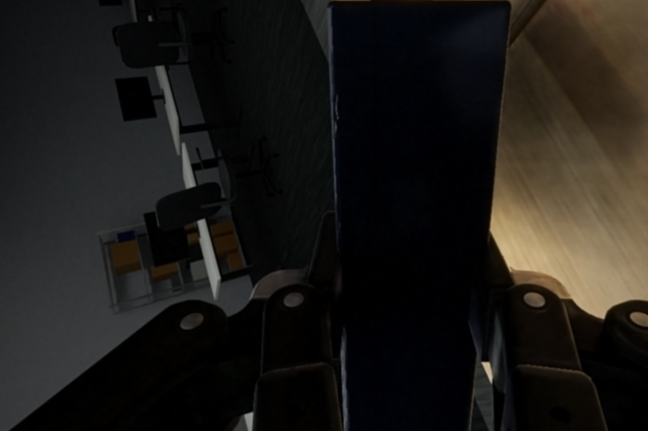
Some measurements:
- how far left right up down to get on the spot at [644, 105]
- right 0.10 m and up 0.02 m
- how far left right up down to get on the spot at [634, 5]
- right 0.10 m and up 0.06 m
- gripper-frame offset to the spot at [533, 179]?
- right 0.08 m, down 0.03 m and forward 0.11 m
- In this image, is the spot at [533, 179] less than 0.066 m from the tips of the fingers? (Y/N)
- N
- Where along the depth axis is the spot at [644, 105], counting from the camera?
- 0.19 m
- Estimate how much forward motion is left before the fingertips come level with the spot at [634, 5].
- 0.08 m
